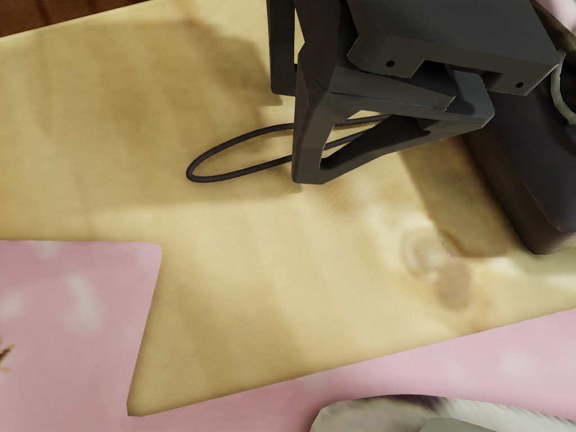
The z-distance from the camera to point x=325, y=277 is 240 mm.
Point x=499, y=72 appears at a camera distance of 168 mm.
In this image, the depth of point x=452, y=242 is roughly 250 mm.
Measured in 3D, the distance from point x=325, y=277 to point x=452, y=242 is 56 mm.
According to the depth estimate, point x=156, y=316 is 229 mm from the camera.
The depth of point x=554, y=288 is 242 mm.
